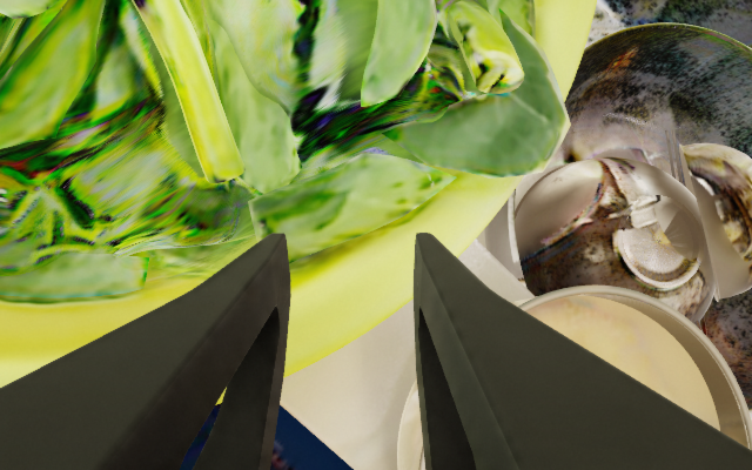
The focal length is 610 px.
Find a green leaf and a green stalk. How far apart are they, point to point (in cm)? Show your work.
Green leaf: at (502, 150), depth ≈ 17.9 cm
Green stalk: at (199, 99), depth ≈ 16.3 cm
Difference in the image plane ≈ 8.6 cm
Depth difference = 17.9 − 16.3 = 1.6 cm
Distance = √(difference in the image plane² + depth difference²) = √(8.6² + 1.6²) = 8.7 cm
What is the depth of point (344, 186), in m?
0.180
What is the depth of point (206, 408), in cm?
6.7
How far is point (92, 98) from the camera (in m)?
0.166
